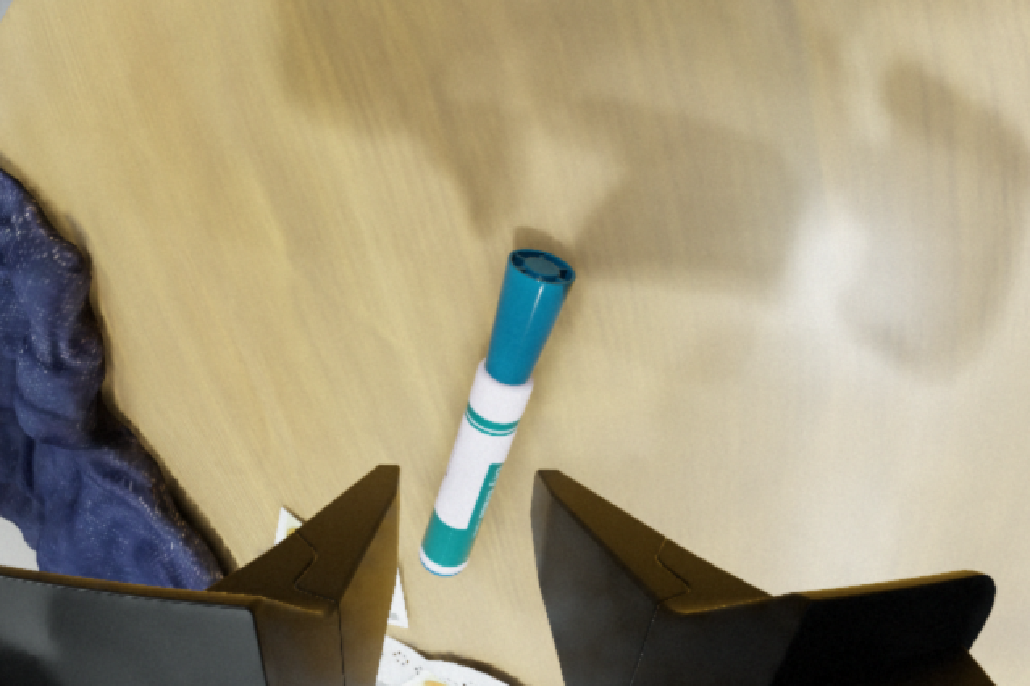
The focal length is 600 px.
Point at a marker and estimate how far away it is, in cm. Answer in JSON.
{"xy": [483, 438], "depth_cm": 17.8}
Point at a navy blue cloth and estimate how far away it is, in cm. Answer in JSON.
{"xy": [10, 404], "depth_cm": 36.4}
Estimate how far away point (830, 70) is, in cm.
9.1
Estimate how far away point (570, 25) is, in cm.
11.5
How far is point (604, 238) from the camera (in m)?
0.143
